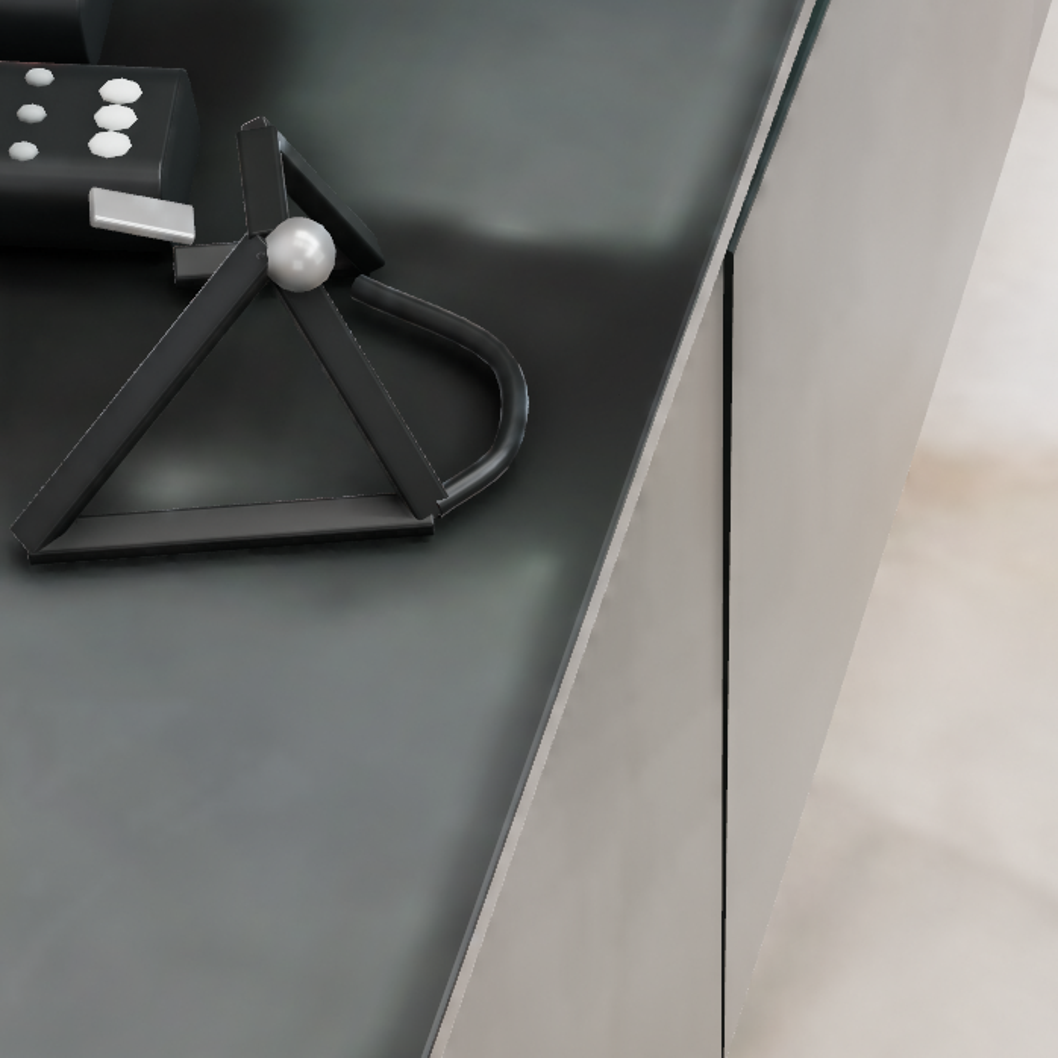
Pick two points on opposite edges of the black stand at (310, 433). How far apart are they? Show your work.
Actual size ≈ 7.4 cm
Edge pixels: (156, 345), (447, 512)
Size in pixels = √((447 - 156)² + (512 - 345)²) = 336 px
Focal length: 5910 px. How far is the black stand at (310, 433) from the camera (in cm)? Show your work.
Depth = focal length × actual size / size in pixels = 5910 × 7.4 / 336 = 130.2 cm
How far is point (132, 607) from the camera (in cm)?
127.9
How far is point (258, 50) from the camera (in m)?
1.39
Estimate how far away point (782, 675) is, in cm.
158.3
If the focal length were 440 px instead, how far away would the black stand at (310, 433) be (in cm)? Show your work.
Depth = focal length × actual size / size in pixels = 440 × 7.4 / 336 = 9.7 cm
